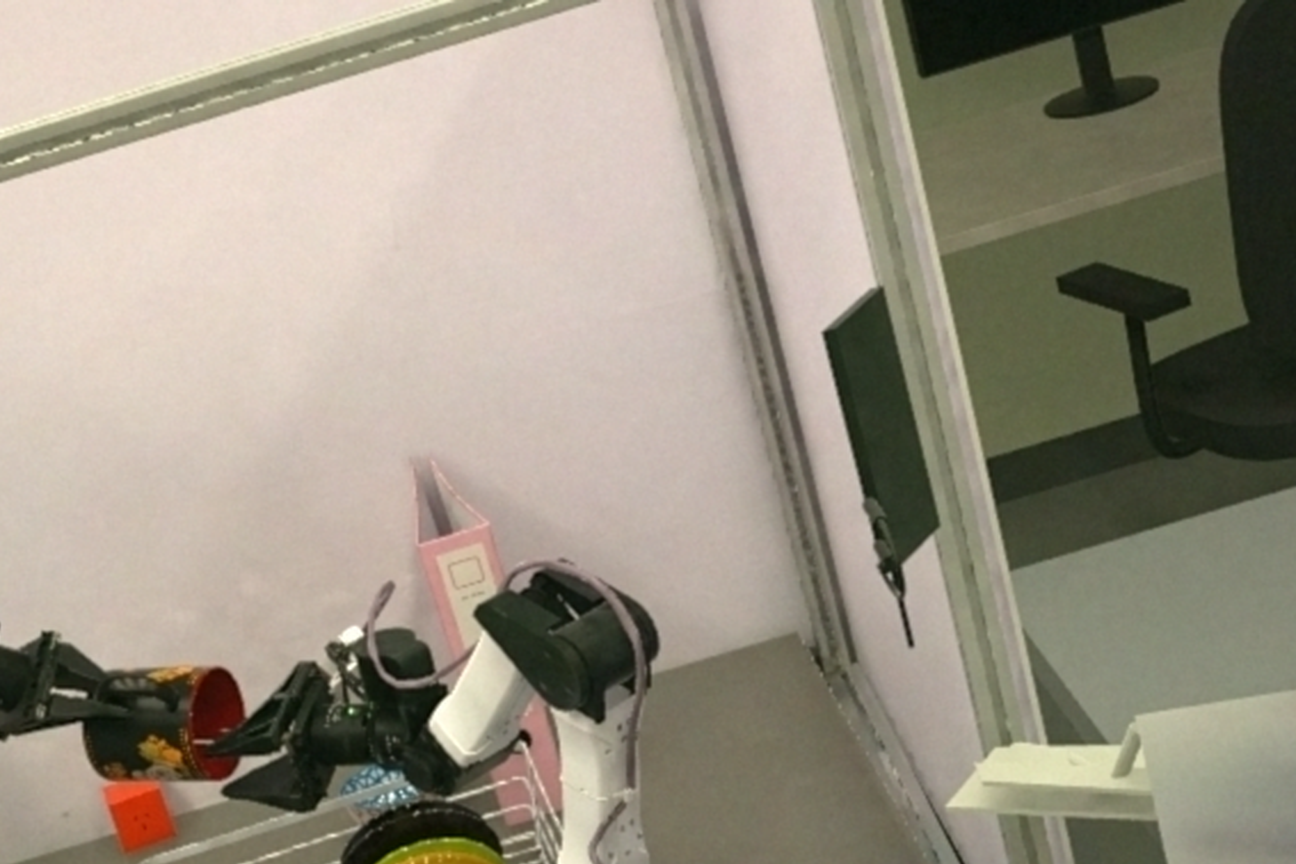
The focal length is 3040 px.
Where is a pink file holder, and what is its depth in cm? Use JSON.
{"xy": [465, 570], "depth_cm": 298.7}
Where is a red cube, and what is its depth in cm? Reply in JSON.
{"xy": [142, 817], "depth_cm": 328.9}
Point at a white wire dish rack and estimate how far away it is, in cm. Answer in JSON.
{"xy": [302, 817], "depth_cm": 297.6}
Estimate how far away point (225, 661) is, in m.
3.309
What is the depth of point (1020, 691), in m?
2.279
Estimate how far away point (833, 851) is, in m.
2.836
